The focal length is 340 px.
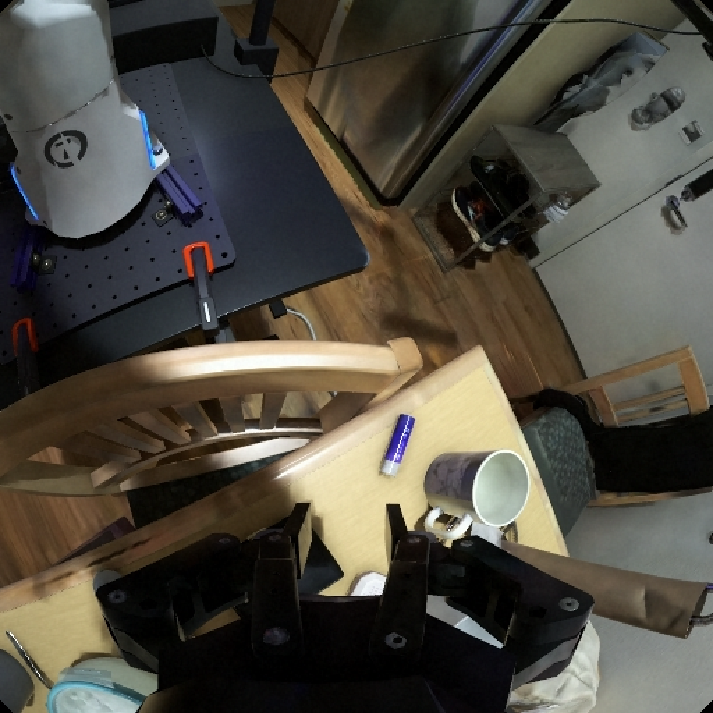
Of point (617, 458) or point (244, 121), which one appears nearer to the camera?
point (244, 121)

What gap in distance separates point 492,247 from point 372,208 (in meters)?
0.549

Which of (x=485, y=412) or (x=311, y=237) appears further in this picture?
(x=485, y=412)

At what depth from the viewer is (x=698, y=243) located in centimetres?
83.5

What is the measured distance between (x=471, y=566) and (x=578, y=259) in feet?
5.858

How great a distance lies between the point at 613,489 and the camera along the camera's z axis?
0.848 m

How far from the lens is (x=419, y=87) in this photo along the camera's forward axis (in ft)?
2.732

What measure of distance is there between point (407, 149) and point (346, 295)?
588 mm

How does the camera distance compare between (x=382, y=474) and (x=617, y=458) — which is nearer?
(x=382, y=474)

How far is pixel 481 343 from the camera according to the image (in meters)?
1.431

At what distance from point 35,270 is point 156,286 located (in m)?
0.156

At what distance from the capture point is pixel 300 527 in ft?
0.415

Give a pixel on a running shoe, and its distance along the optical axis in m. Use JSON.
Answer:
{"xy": [465, 201], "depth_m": 1.218}

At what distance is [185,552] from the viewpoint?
0.092 meters

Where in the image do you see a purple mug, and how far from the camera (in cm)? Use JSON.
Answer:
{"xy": [504, 482], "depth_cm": 33.3}

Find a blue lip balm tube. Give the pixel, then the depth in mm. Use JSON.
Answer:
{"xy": [403, 425], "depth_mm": 355}

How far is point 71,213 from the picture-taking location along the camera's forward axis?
229 mm

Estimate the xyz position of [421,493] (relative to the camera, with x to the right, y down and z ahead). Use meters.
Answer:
(0.073, 0.156, 0.361)

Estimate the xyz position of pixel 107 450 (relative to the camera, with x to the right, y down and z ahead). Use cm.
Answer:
(-29.6, 11.2, 32.0)

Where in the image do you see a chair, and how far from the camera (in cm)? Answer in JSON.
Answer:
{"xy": [329, 362], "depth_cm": 25.6}

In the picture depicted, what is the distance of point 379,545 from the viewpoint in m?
0.331
